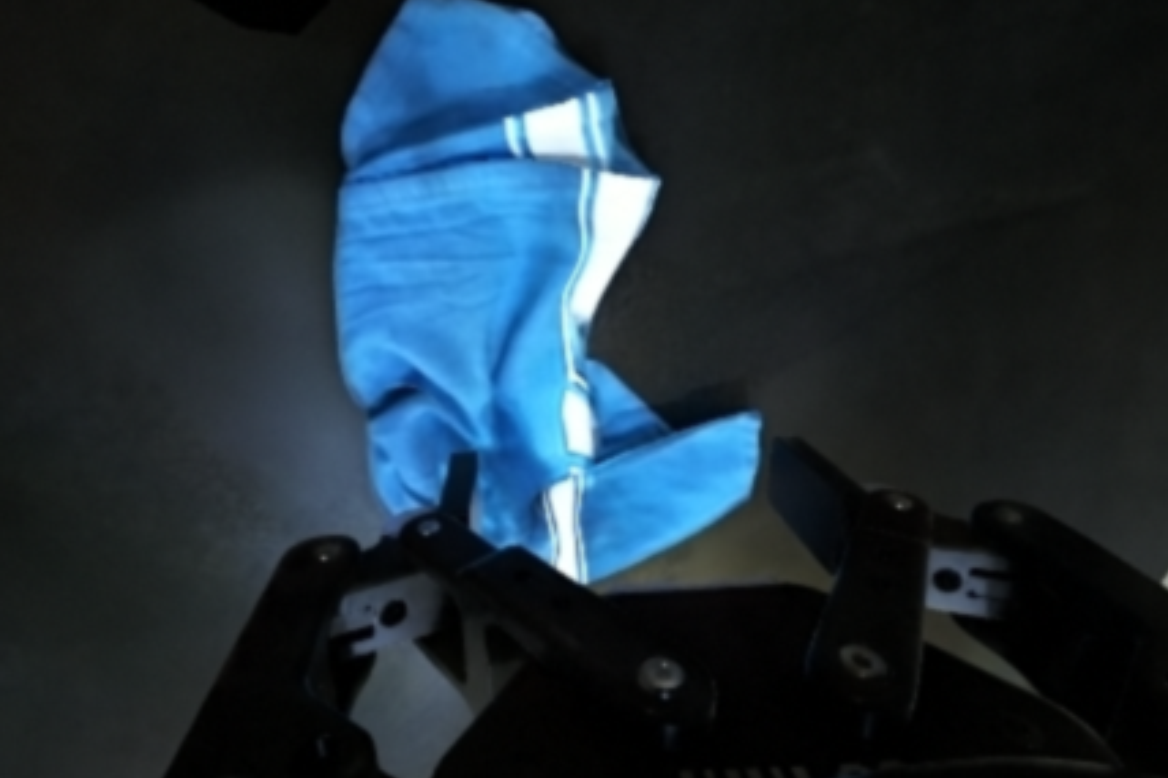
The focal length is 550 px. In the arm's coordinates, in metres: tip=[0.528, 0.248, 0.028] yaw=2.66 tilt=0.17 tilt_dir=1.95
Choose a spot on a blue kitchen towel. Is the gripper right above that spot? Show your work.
Blue kitchen towel: at (517, 249)
Spot straight below the gripper: (553, 356)
Offset right in the picture ≈ -0.013 m
Offset up in the picture ≈ 0.047 m
Picture right, in the arm's axes = (cos(yaw), sin(yaw)) = (cos(2.66), sin(2.66)) = (-0.886, 0.463)
Picture up, in the arm's axes = (-sin(yaw), cos(yaw)) = (-0.463, -0.886)
Move = offset right * picture right + offset up * picture up = -0.013 * (-0.886, 0.463) + 0.047 * (-0.463, -0.886) = (-0.010, -0.048) m
New position = tip + move = (0.528, 0.248) + (-0.010, -0.048) = (0.518, 0.200) m
Distance to move = sqrt((-0.010)^2 + (-0.048)^2) = 0.049 m
Lined up (within 0.02 m)? 0.049 >= 0.02, so no
